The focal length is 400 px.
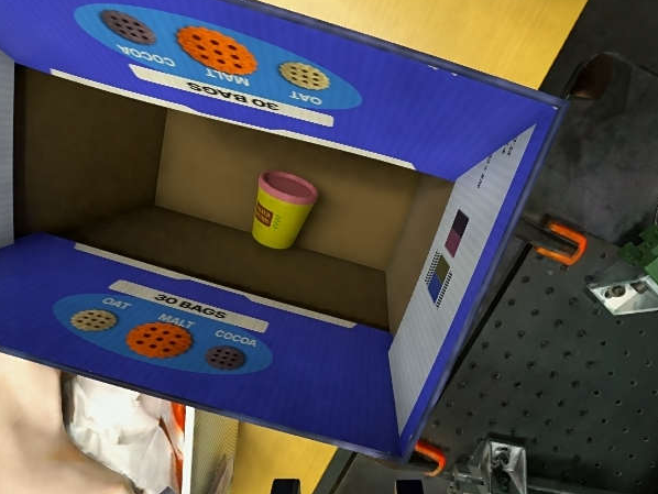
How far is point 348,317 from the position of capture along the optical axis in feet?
0.927

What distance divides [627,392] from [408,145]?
1.273 feet

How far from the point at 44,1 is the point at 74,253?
0.145 m

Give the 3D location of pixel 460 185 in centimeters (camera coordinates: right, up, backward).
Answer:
(6.7, 3.1, -20.0)

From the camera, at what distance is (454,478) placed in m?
0.433

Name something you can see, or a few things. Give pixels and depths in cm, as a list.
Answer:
- yellow tub (271,217): 33.9 cm

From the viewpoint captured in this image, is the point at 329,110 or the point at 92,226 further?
the point at 92,226

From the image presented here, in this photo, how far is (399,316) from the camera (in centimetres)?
26.4

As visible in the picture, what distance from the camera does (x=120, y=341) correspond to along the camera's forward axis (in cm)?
19.8

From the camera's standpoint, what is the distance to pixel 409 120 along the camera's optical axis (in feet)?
0.541

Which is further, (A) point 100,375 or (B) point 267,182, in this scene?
(B) point 267,182

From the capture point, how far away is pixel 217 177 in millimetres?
380

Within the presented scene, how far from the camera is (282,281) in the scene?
1.016ft

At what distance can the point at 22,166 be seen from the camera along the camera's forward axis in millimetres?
244

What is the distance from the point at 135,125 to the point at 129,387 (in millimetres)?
229

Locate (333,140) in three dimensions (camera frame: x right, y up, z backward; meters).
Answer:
(0.003, 0.054, -0.203)

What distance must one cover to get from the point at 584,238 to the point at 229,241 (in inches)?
12.30

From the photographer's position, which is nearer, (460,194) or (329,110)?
(329,110)
